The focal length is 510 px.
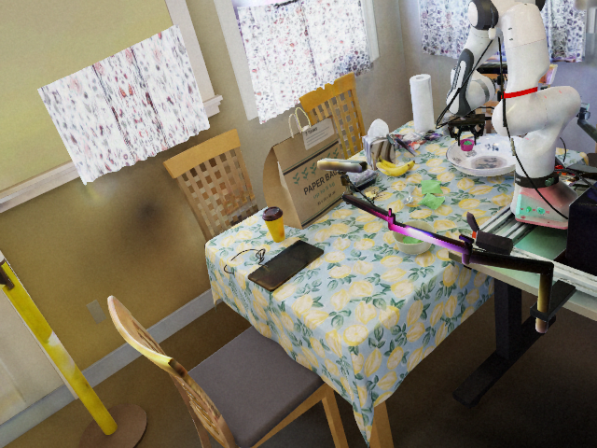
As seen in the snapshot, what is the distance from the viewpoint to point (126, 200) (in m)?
2.483

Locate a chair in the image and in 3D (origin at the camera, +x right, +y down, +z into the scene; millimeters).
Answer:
[249, 395], at (-168, 586, 1742)

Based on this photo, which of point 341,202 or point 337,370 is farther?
point 341,202

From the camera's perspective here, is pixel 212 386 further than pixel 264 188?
No

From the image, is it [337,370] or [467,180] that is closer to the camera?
[337,370]

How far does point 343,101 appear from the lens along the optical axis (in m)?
3.043

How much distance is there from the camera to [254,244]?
6.731ft

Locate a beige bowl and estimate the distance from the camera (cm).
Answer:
(419, 250), 173.4 cm

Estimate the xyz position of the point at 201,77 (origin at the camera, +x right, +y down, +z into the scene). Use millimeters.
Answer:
(-479, -724, 2523)

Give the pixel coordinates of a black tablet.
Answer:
[298, 249]

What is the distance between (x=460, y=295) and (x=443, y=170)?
67.3 cm

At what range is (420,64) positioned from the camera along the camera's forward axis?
3.340m

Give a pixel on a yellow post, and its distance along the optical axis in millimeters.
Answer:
(116, 424), 2342 millimeters

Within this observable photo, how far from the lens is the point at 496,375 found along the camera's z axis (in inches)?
79.42

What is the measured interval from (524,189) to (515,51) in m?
0.423

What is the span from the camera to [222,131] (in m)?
2.705

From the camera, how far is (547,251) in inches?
60.85

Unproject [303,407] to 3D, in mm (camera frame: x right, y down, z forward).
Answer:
(18, 640, 1775)

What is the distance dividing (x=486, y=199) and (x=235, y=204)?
1311 millimetres

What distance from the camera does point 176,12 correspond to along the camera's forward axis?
7.714 feet

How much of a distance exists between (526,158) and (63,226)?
1946 mm
